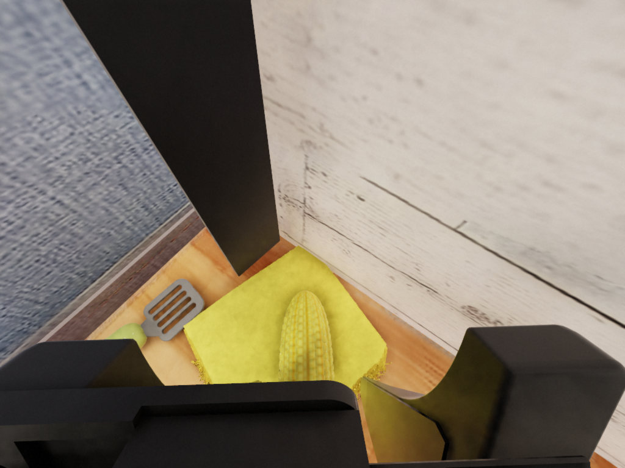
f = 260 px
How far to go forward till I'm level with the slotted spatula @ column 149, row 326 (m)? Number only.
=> 0.044
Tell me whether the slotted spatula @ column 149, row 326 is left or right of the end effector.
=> left
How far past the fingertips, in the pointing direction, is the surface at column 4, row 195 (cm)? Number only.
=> 1.9
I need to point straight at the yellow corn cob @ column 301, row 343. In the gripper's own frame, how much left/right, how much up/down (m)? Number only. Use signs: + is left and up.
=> [0.006, 0.015]
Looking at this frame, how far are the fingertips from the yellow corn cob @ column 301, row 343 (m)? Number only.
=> 0.022
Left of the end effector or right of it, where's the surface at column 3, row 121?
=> left
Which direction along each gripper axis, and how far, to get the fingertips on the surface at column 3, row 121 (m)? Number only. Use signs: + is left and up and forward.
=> [0.131, 0.135, 0.015]
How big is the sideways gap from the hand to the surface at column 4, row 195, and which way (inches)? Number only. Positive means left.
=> 5.8
